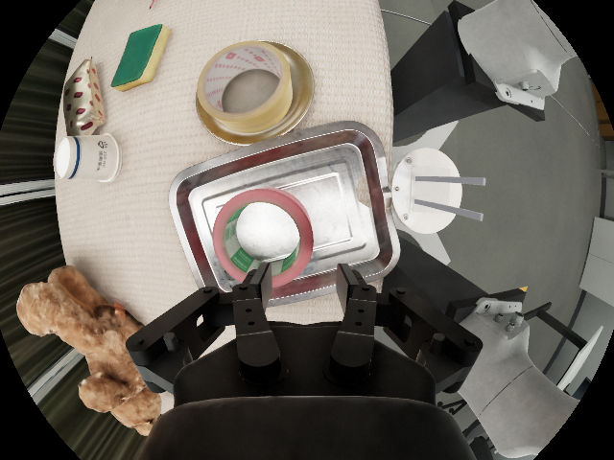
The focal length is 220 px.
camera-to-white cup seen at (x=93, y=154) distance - 18cm
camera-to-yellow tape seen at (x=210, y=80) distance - 18cm
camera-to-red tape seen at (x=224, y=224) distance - 21cm
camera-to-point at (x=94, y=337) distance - 19cm
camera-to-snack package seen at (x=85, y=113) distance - 17cm
